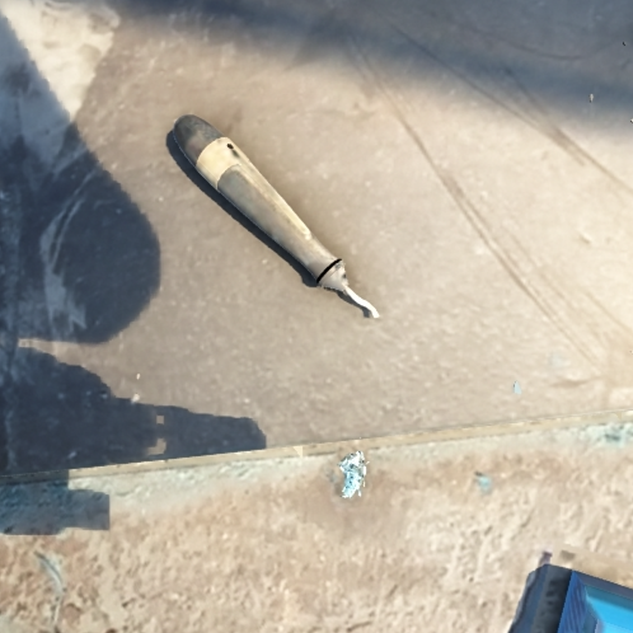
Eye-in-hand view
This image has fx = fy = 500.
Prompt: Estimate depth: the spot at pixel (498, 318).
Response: 263 millimeters

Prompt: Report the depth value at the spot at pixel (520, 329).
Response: 260 millimeters

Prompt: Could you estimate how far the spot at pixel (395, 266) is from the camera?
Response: 273 millimeters

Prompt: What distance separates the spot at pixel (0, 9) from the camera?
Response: 322 millimeters

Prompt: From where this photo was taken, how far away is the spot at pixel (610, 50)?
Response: 250 millimeters

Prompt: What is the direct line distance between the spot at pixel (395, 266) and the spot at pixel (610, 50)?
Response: 157 millimeters

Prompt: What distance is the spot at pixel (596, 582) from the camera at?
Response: 269 millimeters

